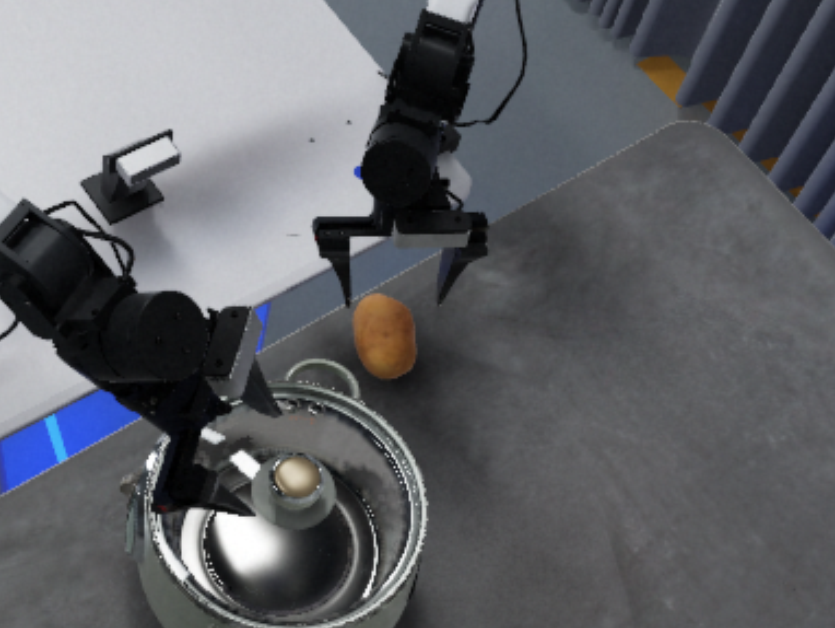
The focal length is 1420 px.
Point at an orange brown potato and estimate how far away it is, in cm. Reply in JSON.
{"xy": [372, 314], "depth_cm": 140.0}
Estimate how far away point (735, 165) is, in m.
1.633
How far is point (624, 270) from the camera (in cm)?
153.9
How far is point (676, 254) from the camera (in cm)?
155.9
